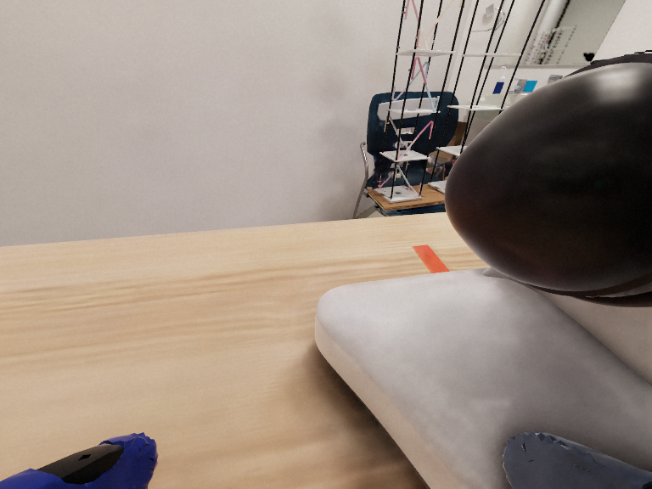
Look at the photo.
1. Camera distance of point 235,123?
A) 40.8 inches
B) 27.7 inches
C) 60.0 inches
B
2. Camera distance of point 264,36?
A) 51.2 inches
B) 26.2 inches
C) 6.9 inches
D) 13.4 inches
B
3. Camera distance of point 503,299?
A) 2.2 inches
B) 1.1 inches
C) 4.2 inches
C
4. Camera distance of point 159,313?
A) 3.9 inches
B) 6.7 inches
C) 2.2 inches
B
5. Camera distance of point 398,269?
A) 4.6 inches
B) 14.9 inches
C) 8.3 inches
C
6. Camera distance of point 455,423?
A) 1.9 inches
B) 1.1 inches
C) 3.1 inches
C
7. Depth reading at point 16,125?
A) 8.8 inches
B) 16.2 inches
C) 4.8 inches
B
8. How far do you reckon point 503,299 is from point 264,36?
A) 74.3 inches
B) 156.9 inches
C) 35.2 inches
C
